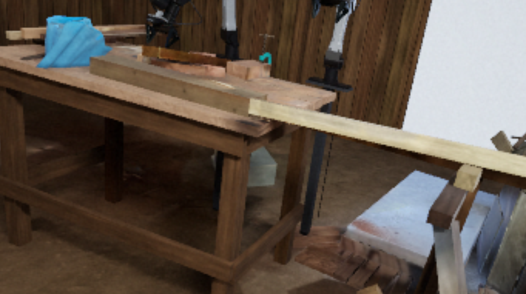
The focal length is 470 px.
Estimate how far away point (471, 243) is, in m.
2.495
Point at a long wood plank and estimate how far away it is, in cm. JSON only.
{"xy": [139, 76], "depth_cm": 162.1}
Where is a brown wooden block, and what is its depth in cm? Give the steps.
Pixel: (233, 70)
Edges: (226, 70), (269, 70)
Size in the image = 269 - 226 = 43 px
Actual size: about 20.5 cm
Depth = focal length * actual size / size in the image = 470 * 20.5 / 43 = 224.1 cm
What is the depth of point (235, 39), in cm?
232.3
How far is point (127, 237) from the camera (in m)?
1.797
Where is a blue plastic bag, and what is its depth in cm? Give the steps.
Pixel: (73, 46)
Edges: (74, 16), (74, 67)
Size in the image = 67 - 16 = 51 px
Actual size: about 19.5 cm
Depth = focal length * actual size / size in the image = 470 * 19.5 / 51 = 179.7 cm
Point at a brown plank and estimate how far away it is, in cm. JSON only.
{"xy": [158, 53], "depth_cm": 178.6}
